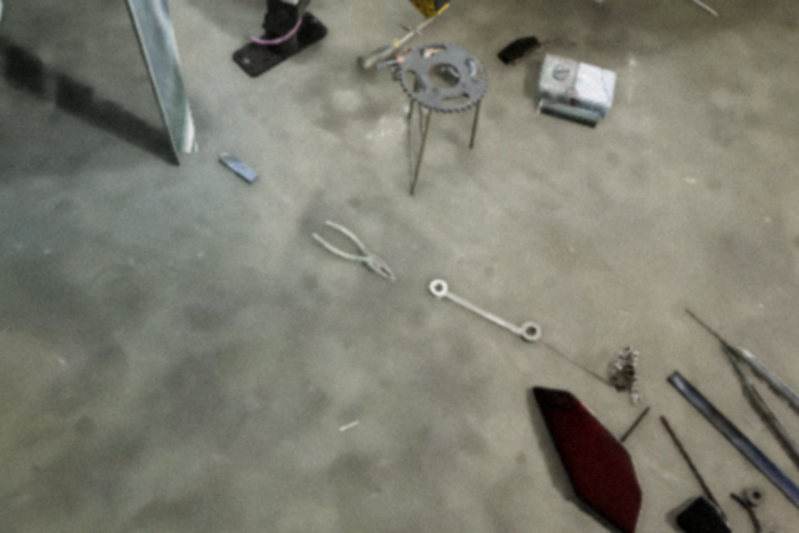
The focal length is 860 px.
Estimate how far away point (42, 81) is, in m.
1.637
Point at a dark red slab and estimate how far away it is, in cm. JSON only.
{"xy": [605, 495], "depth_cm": 139.3}
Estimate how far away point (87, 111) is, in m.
1.622
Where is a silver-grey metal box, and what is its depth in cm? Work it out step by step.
Location: (572, 89)
Edge pixels: (537, 81), (611, 102)
Size in the image = √((611 − 537)² + (102 − 81)²) = 77 px
Physical size ≈ 15.5 cm
Depth = focal length × physical size ÷ size in the image = 860 × 15.5 ÷ 77 = 173.1 cm
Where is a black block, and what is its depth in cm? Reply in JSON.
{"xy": [697, 522], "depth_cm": 140.4}
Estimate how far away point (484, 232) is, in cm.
162.2
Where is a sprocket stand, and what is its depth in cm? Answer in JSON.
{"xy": [409, 64], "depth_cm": 150.1}
